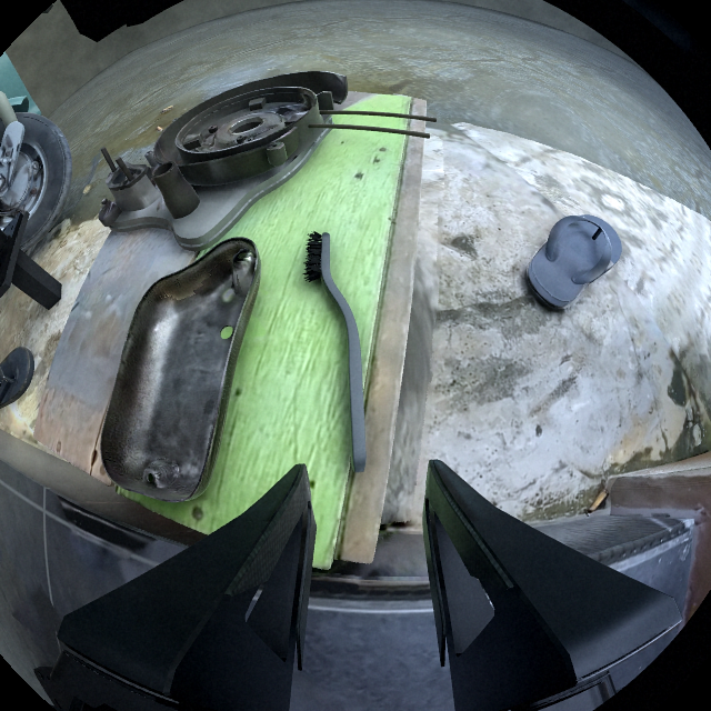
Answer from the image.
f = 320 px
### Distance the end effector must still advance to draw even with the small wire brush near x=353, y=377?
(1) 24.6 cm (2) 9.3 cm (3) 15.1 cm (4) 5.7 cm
2

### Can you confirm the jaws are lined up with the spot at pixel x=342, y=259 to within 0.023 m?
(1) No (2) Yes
1

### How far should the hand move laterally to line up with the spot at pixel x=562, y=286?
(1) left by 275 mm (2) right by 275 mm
2

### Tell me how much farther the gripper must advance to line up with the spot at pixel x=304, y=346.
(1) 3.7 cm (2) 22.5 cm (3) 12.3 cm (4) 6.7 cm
3

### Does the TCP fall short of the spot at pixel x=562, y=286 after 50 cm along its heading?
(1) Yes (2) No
2

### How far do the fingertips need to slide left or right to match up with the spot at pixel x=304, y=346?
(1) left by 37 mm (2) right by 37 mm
1

